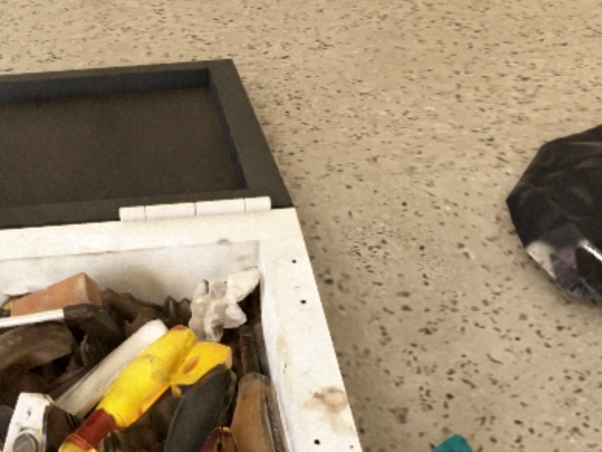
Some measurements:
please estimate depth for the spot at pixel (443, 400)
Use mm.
430
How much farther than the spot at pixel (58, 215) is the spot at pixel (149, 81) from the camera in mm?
256
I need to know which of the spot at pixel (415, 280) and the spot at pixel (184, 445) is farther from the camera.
spot at pixel (415, 280)
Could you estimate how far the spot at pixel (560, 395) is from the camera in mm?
442
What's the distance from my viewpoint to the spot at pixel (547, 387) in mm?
445
